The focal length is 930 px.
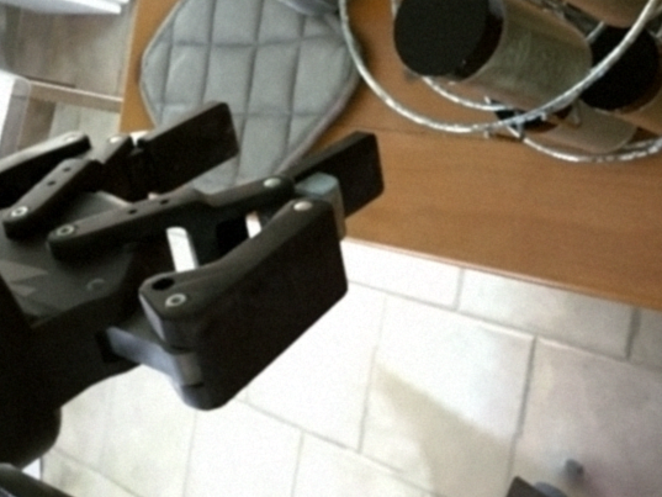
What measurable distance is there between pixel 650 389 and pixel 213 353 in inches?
52.60

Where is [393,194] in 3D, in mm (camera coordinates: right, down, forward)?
(45, -39, 671)

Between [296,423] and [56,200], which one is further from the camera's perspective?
[296,423]

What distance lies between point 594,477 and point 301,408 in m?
0.61

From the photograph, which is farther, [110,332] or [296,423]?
[296,423]

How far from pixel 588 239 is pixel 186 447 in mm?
1649

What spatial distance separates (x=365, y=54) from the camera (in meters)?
0.69

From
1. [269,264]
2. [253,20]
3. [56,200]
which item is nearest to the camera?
[269,264]

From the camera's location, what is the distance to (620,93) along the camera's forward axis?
0.45 m

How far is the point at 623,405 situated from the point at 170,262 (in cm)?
132.1

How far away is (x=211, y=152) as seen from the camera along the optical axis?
12.99 inches

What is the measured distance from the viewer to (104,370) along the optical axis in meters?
0.23

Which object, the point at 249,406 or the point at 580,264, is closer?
the point at 580,264

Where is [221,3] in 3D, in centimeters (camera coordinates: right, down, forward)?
(-9.4, -21.0, 78.0)

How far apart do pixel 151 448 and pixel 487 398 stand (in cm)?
90.7

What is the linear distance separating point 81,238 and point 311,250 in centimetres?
6.0

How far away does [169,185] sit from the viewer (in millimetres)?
320

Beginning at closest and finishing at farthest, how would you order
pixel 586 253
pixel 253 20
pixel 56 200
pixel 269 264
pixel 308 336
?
1. pixel 269 264
2. pixel 56 200
3. pixel 586 253
4. pixel 253 20
5. pixel 308 336

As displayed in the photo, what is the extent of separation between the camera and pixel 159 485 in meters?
2.14

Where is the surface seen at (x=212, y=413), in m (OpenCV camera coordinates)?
(-0.260, 0.360, 2.040)

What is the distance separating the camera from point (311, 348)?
1866 mm

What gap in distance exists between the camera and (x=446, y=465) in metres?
1.66

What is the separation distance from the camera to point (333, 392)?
1825 millimetres
